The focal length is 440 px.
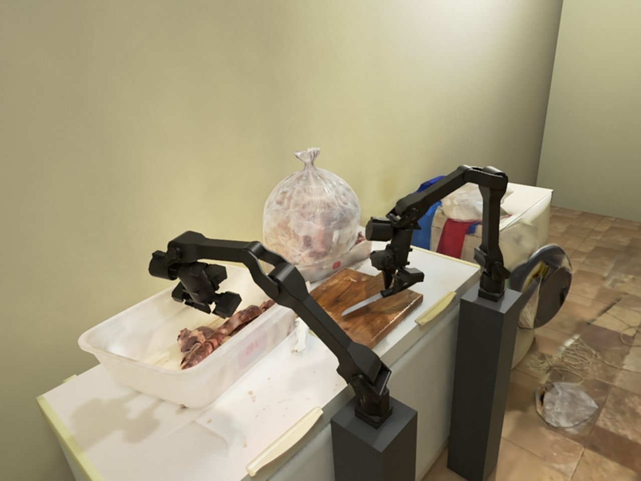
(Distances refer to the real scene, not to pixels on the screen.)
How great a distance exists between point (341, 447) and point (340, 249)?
64.1 centimetres

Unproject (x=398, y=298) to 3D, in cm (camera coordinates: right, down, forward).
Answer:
(23.9, 17.9, 136.2)

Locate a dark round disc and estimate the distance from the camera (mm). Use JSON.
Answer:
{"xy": [552, 289], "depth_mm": 2073}

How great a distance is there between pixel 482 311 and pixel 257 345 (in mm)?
696

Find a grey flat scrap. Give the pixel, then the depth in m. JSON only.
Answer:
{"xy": [568, 408], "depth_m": 1.933}

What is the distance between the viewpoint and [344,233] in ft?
4.69

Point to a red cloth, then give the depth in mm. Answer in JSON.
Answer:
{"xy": [458, 231], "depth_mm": 1828}

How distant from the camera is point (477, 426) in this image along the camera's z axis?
154.4 centimetres

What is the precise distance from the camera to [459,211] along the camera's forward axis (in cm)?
180.9

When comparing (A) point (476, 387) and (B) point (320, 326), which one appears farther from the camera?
(A) point (476, 387)

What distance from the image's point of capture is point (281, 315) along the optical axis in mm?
1210

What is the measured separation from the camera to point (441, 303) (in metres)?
1.37

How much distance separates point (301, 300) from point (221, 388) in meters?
0.34

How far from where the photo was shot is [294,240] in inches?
55.18

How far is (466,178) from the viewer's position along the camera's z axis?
3.910 ft

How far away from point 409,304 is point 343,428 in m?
0.47

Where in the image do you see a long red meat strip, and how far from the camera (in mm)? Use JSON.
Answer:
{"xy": [209, 347], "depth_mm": 1156}

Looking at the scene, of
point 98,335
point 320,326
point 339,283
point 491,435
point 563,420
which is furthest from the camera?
point 563,420

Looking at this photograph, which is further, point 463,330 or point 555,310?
point 555,310

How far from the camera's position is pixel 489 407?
1481 mm

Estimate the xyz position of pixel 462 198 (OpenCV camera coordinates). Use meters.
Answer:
(0.569, -0.170, 1.781)
